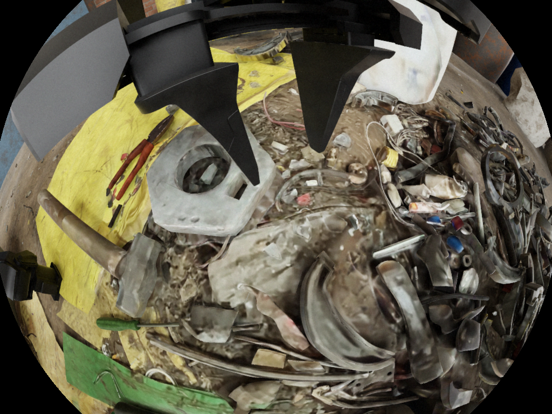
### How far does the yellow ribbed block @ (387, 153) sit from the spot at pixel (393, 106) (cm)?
About 10.7 cm.

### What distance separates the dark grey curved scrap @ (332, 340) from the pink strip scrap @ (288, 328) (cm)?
They're about 4.5 cm apart.

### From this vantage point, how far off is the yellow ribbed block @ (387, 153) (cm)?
Close to 27.3 cm.

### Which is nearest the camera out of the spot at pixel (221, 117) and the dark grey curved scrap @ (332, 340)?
It looks like the spot at pixel (221, 117) is nearer.

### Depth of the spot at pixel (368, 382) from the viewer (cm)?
Close to 14.8 cm.

